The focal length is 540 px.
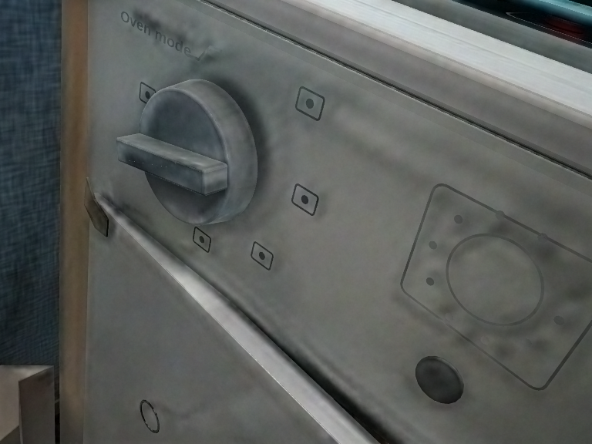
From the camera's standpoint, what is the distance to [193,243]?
18.7cm

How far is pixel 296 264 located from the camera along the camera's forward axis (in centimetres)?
15.7

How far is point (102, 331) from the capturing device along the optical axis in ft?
0.796

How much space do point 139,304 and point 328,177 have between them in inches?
4.22

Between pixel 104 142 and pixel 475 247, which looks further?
pixel 104 142

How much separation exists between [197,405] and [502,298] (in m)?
0.122

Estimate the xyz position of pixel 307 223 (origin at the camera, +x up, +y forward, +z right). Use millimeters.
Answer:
(0, 150, 3)

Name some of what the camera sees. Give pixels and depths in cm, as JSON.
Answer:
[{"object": "stove knob", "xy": [178, 139], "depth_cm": 15.9}]

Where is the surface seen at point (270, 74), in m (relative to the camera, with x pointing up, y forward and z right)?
(0.039, 0.143, -0.007)

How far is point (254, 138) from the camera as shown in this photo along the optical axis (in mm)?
154

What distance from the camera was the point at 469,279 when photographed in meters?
0.123

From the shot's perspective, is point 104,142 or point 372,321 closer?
point 372,321

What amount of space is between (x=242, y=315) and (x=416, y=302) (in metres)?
0.066

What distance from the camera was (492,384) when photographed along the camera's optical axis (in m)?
0.127

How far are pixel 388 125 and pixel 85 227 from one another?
6.29 inches

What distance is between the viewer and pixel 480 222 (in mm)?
117

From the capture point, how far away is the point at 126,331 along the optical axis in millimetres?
225

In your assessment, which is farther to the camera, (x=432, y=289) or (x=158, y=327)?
(x=158, y=327)
